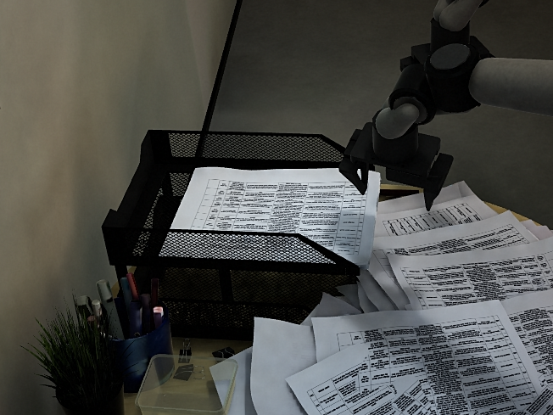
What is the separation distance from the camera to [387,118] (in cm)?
121.8

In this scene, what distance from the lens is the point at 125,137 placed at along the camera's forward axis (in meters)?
1.94

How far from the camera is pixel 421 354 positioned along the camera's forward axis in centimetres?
132.9

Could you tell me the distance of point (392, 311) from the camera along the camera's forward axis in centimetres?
137.0

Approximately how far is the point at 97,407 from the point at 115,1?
883 millimetres

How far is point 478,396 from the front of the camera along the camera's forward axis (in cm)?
128.8

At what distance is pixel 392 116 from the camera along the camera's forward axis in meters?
1.21

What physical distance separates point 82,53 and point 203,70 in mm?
1137

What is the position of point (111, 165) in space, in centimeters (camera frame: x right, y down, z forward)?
(-29.4, -7.4, 183.5)

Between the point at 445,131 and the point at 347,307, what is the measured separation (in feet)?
4.63

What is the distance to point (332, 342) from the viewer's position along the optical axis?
1327mm

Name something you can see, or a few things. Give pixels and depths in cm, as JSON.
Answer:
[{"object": "clear plastic box", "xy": [166, 409], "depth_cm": 125.1}, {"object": "green potted plant", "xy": [98, 382], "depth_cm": 124.2}, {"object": "white printed sheet", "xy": [369, 411], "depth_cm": 127.0}]

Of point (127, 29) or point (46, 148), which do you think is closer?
point (46, 148)

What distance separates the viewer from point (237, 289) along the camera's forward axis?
5.011 feet

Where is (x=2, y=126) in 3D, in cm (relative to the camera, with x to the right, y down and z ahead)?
(-34.9, -10.2, 131.2)

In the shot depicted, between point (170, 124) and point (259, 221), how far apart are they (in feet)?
3.19

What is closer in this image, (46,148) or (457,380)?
(457,380)

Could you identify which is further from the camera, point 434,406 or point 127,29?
point 127,29
